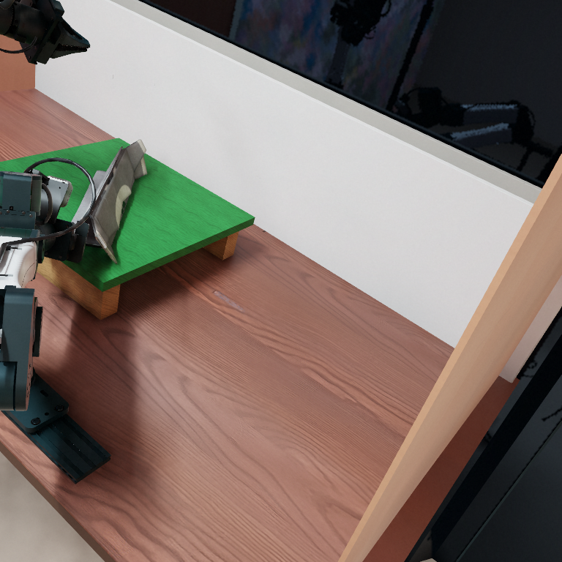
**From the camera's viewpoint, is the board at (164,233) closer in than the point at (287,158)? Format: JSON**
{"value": true}

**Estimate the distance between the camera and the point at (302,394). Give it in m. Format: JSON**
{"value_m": 1.05}

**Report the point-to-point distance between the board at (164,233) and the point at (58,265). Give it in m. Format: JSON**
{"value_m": 0.21}

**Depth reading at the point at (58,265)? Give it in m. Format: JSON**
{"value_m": 1.10}

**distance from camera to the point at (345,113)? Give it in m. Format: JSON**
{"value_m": 1.28}

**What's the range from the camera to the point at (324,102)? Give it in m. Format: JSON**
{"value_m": 1.31}

